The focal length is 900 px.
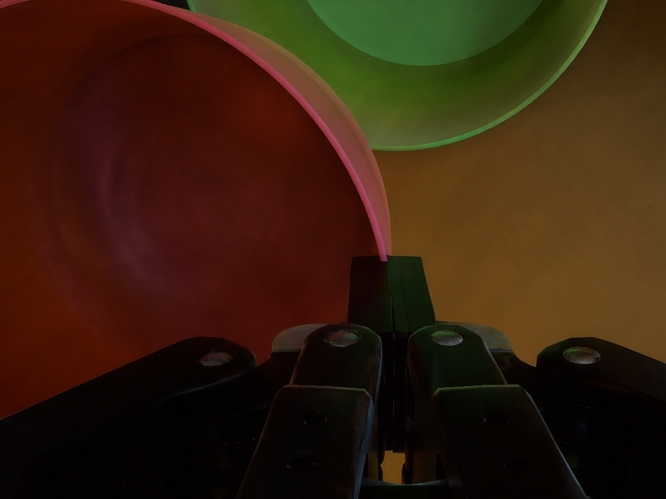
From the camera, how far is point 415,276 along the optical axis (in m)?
0.162

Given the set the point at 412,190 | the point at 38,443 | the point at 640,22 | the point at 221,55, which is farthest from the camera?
the point at 412,190

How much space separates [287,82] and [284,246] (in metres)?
0.070

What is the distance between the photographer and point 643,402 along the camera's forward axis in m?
0.114

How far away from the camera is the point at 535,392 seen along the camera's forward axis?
0.128 metres

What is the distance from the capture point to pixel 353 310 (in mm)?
148

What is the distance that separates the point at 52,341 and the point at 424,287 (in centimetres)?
12.2

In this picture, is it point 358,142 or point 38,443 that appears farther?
point 358,142

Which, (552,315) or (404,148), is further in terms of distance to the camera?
(552,315)

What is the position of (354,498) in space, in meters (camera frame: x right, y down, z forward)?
(0.002, 0.025, 0.089)

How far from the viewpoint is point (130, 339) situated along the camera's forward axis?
0.814 ft

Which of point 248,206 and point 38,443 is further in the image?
point 248,206

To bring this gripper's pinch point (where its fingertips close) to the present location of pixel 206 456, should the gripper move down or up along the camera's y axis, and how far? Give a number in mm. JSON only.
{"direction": "down", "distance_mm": 18}

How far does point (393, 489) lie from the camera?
0.101 metres

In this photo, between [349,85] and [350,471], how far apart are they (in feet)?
0.653

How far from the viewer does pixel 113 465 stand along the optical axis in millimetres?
112

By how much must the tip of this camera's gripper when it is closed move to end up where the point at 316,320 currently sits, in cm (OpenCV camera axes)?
(-1.4, 0.7, 5.4)

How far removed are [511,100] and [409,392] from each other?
0.133m

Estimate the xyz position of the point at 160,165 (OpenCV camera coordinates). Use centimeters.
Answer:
(-4.3, -2.1, 22.7)

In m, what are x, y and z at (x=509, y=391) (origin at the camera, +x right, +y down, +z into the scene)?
(0.021, 0.017, 0.107)

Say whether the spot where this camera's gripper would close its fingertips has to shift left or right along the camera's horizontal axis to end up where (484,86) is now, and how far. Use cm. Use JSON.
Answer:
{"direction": "right", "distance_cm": 3.4}

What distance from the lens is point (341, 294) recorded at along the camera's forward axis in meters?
0.226

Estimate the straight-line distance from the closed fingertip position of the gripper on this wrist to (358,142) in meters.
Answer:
0.035

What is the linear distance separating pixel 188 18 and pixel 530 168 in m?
0.154

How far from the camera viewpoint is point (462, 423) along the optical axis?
101 millimetres

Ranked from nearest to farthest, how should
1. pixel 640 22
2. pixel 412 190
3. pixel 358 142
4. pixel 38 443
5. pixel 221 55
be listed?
pixel 38 443
pixel 358 142
pixel 221 55
pixel 640 22
pixel 412 190

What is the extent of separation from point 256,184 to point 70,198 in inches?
2.11
